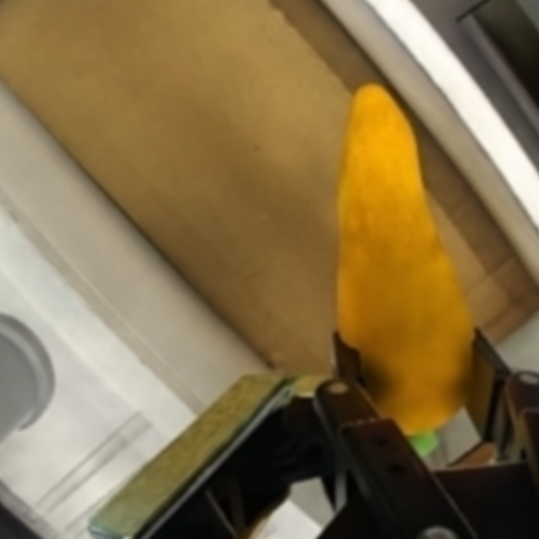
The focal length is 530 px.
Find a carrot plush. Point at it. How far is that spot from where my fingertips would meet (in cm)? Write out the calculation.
Where the fingertips would meet: pixel (405, 353), depth ≈ 17.3 cm
Carrot plush: pixel (391, 224), depth ≈ 14.5 cm
Ahead = object depth - fingertip depth = 14.5 - 17.3 = -2.8 cm
Right of the fingertips ≈ -0.8 cm
Down from the fingertips ≈ -3.7 cm
Distance = sqrt(ahead^2 + right^2 + down^2) = sqrt((-2.8)^2 + (-0.8)^2 + (-3.7)^2) = 4.7 cm
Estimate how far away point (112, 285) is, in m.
0.219
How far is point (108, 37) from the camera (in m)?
0.226
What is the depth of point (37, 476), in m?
0.213
